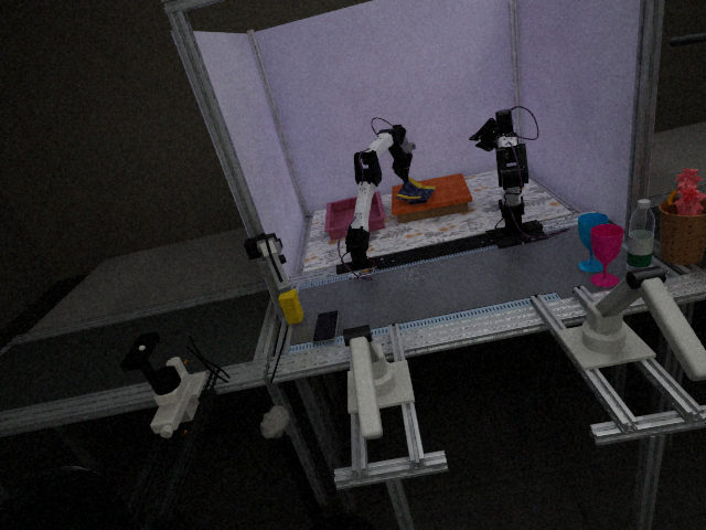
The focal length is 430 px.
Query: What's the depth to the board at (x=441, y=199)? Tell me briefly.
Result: Depth: 1.97 meters.
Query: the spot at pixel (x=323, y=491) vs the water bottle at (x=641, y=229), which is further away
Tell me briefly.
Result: I think the spot at pixel (x=323, y=491).
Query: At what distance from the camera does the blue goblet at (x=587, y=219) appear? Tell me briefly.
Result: Around 1.35 meters.
